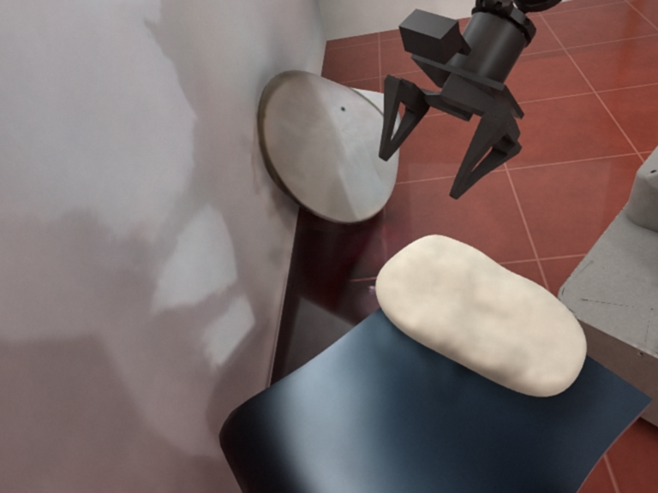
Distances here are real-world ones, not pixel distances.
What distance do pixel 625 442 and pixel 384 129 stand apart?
2.682ft

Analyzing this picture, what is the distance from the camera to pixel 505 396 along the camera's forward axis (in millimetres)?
628

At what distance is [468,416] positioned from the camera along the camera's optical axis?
621mm

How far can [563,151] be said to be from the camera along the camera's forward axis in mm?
1521

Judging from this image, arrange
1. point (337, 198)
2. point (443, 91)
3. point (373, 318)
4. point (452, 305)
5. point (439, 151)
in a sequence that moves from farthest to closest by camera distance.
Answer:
point (439, 151) → point (337, 198) → point (373, 318) → point (452, 305) → point (443, 91)

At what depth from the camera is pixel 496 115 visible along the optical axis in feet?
1.277

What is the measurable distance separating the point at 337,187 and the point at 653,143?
3.359 ft

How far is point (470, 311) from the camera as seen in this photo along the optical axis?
0.667m

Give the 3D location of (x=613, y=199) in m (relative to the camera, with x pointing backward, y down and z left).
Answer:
(-1.319, -0.135, -0.824)

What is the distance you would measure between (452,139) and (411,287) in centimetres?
111.9

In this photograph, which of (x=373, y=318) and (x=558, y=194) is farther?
(x=558, y=194)

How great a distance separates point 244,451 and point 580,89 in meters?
1.770

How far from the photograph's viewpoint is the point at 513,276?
2.287 feet

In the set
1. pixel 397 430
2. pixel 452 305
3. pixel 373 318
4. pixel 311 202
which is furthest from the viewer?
pixel 311 202

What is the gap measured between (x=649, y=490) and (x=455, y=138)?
48.11 inches

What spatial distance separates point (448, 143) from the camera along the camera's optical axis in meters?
1.687

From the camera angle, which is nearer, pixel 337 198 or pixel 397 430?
pixel 397 430

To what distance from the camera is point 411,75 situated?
211.5 centimetres

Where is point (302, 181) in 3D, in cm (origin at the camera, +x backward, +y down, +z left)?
(-128.6, -17.5, 6.7)

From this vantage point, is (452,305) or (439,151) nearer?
(452,305)

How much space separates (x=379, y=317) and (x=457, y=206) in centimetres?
79.0

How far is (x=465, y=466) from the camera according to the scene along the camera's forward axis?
1.898 feet

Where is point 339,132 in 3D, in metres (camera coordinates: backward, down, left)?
(-1.516, -0.363, -0.038)
